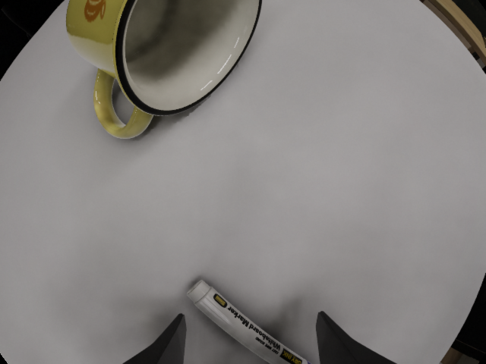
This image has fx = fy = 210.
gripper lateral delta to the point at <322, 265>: right 1.8 in
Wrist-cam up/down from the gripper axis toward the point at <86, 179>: up
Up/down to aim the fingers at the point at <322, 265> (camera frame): up
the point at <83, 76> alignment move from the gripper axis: left 5.8 in; up 6.7 in
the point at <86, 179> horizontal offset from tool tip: left 4.6 in
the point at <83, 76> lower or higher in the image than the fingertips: higher
